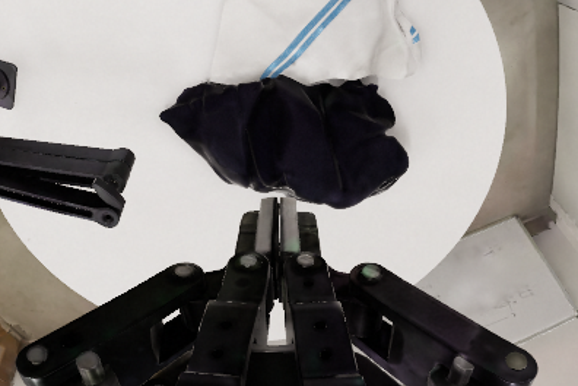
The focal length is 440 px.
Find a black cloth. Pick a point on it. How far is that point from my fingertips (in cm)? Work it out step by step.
Where the fingertips would meet: at (279, 219), depth ≈ 16.7 cm
Black cloth: at (314, 160), depth ≈ 53.8 cm
Ahead = object depth − fingertip depth = 53.8 − 16.7 = 37.1 cm
Right of the fingertips ≈ 3.8 cm
Down from the fingertips ≈ 0.2 cm
Straight-line distance = √(ahead² + right² + down²) = √(37.1² + 3.8² + 0.2²) = 37.3 cm
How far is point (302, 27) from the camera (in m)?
0.534
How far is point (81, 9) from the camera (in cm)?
52.7
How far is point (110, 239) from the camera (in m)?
0.714
